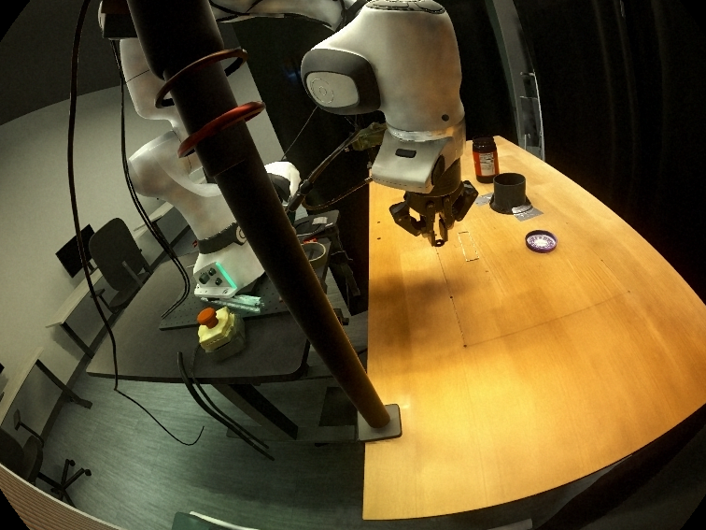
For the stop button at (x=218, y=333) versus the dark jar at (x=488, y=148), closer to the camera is the stop button.
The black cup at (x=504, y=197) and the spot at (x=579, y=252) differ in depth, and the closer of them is the spot at (x=579, y=252).
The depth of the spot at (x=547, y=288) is 16 inches.
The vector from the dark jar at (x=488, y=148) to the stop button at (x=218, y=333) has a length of 30 inches.
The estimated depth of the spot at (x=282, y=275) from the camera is 7 inches.
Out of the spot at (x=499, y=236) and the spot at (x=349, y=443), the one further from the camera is the spot at (x=349, y=443).
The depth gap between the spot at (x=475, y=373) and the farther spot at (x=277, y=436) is 28 inches.
